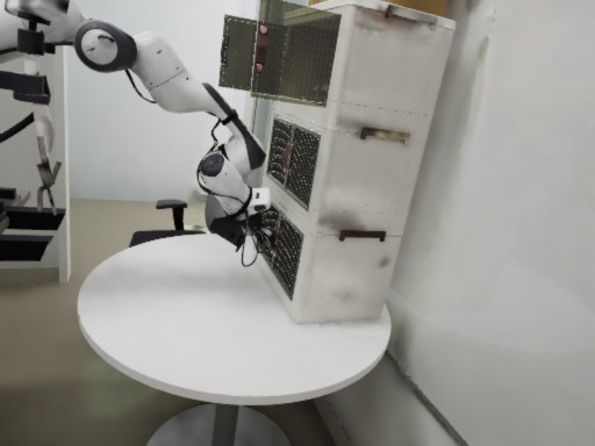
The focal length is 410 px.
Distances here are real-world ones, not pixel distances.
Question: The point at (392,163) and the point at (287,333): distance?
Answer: Around 52cm, point to point.

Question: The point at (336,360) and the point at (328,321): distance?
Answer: Around 17cm, point to point.

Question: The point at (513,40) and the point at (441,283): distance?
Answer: Around 62cm, point to point.

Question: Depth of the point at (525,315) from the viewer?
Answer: About 88cm.

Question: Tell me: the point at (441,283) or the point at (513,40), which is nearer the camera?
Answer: I'd say the point at (513,40).

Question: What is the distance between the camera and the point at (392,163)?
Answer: Maybe 106cm.

